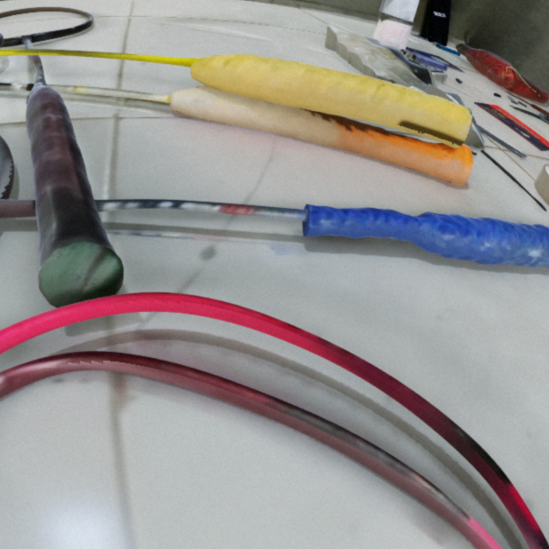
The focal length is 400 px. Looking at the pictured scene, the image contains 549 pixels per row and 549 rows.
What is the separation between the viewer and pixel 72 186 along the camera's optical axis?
0.14 m

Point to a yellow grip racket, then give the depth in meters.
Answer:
[411,118], 0.249 meters

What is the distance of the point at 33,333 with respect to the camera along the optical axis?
0.11 meters

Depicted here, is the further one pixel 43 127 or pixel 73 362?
pixel 43 127

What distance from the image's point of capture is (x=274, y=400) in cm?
12.8

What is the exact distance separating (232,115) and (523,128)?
1.566ft

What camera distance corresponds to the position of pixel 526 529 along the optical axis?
0.323 feet

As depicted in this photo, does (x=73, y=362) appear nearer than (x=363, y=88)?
Yes

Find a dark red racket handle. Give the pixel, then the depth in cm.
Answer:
[80, 232], 11.9 cm

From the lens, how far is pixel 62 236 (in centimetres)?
11.6

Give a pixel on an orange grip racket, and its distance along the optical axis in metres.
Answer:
(222, 105), 0.262 metres

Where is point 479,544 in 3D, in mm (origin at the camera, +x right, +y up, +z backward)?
(73, -94, -104)

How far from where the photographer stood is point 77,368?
0.12 meters

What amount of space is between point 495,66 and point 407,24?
277 millimetres

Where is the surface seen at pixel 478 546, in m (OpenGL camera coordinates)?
(0.073, -0.096, -0.105)

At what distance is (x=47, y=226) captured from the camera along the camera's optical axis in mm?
123

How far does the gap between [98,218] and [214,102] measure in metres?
0.16

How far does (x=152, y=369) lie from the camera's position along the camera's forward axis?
0.415ft

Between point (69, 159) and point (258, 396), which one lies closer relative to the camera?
point (258, 396)

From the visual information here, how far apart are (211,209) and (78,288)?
0.07 meters
